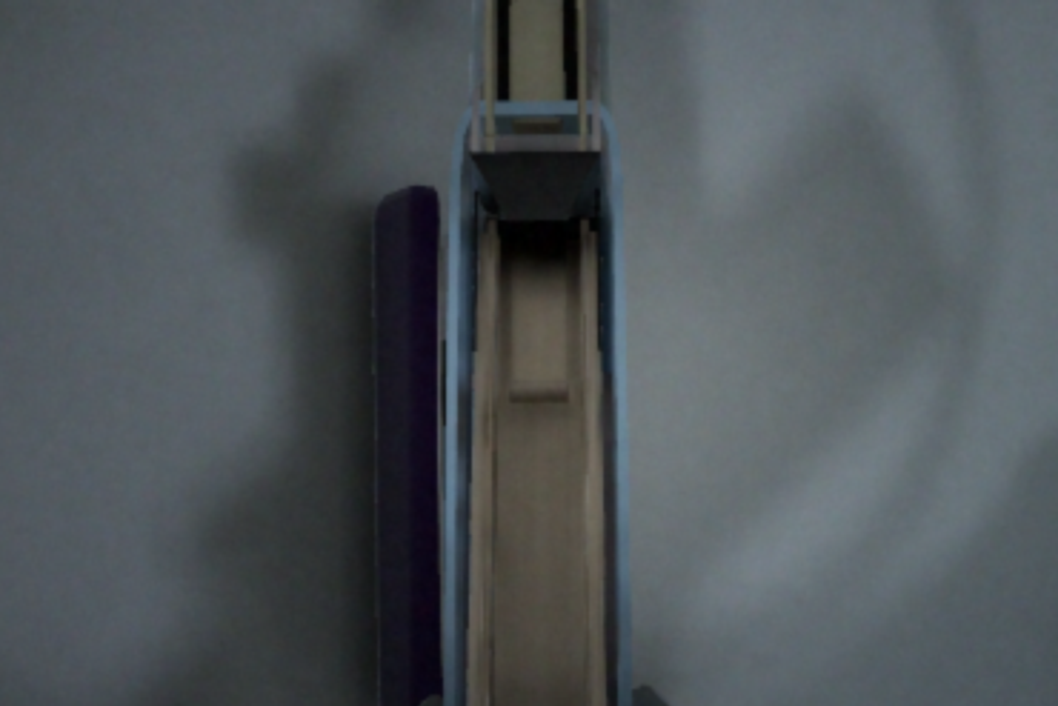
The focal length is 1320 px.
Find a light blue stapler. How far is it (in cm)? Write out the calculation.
Pixel: (561, 430)
Edges: (446, 411), (625, 411)
Apparent size = 625 − 446 = 179 px
Real size ≈ 1.9 cm
Depth = focal length × real size ÷ apparent size = 1320 × 1.9 ÷ 179 = 14.0 cm
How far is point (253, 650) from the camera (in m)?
0.218
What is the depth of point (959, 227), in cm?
34.1
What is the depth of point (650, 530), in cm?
27.2
